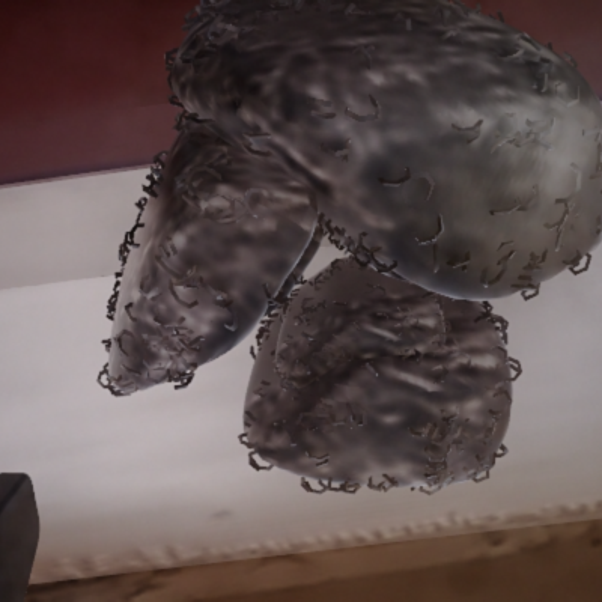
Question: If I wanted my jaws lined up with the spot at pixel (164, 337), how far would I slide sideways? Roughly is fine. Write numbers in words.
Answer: three centimetres left

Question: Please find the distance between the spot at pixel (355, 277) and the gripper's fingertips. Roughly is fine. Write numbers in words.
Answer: six centimetres

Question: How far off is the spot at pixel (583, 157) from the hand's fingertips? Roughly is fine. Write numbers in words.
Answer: six centimetres

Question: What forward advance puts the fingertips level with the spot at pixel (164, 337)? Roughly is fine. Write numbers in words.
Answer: three centimetres

